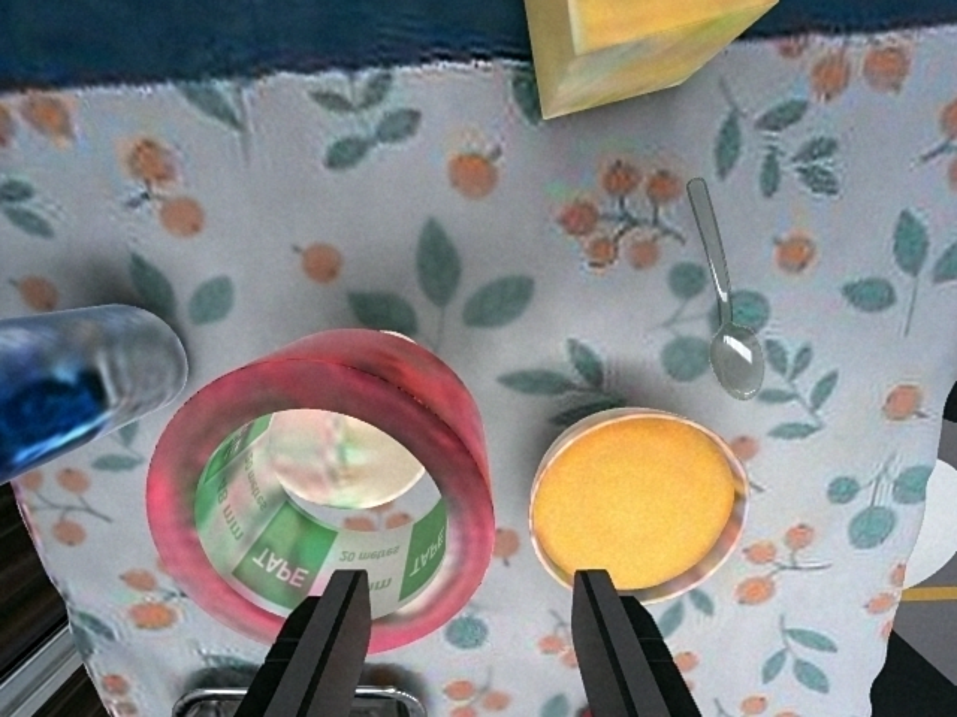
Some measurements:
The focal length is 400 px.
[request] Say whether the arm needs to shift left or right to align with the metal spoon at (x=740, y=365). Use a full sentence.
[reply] Relative to the end effector, the metal spoon falls on the right.
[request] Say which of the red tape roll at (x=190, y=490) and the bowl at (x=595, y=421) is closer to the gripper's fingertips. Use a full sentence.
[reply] Out of the red tape roll and the bowl, the TCP is closer to the red tape roll.
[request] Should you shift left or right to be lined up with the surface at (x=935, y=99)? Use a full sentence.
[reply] With respect to the fingers, the surface at (x=935, y=99) is located on the right.
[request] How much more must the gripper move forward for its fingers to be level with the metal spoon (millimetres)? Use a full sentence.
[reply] Measured along the approach axis, the fingertips are short of the metal spoon by 158 millimeters.
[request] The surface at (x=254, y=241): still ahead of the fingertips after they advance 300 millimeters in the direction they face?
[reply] No.
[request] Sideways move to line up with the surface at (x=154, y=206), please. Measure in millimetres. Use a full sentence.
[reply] To line the gripper up with the surface at (x=154, y=206), it needs to move 177 millimeters to the left.
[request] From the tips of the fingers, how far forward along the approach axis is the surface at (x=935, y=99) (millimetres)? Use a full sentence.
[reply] The axial distance from the jaws to the surface at (x=935, y=99) is 161 millimeters.
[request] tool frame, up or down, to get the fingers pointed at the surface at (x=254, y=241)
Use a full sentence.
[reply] For pointing at the surface at (x=254, y=241), the required vertical shift in gripper coordinates is up.
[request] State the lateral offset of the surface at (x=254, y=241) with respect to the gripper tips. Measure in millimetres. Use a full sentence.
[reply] Compared with the fingertips, the surface at (x=254, y=241) sits off to the side by 124 millimeters to the left.
